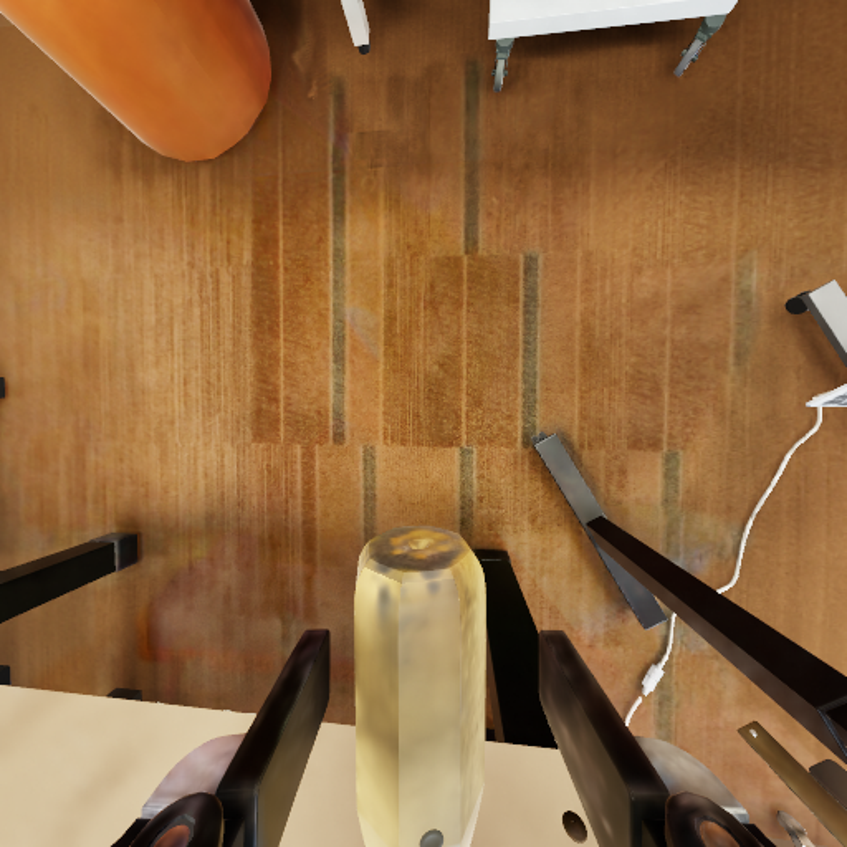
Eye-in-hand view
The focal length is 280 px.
The gripper is lined up with the clamp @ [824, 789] once it moves 0.287 m right and 0.196 m down.
Measured along the approach axis, the fingertips are short of the clamp by 0.112 m.
